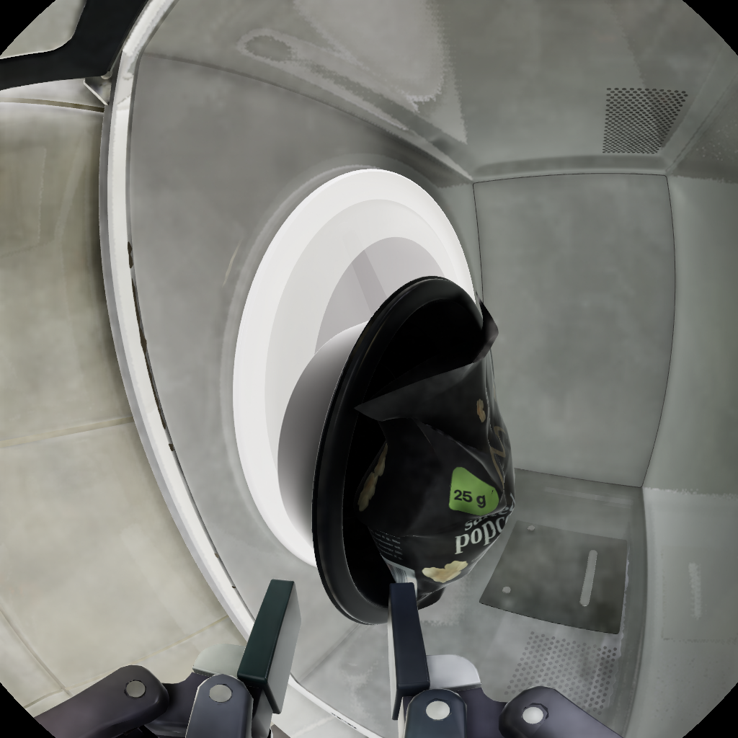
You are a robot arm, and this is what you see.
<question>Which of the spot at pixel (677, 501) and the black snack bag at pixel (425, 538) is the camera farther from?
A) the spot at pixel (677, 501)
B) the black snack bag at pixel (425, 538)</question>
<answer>A)</answer>
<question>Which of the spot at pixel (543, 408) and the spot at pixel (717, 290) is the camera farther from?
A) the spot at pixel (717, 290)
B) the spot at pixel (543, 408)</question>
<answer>B)</answer>
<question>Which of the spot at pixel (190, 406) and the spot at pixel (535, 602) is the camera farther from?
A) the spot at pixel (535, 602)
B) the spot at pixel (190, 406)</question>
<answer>A)</answer>
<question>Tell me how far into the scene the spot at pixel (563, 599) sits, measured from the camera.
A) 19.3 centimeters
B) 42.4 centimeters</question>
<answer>A)</answer>
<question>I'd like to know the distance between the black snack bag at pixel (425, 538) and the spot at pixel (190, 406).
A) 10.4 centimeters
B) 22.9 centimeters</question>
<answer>A)</answer>
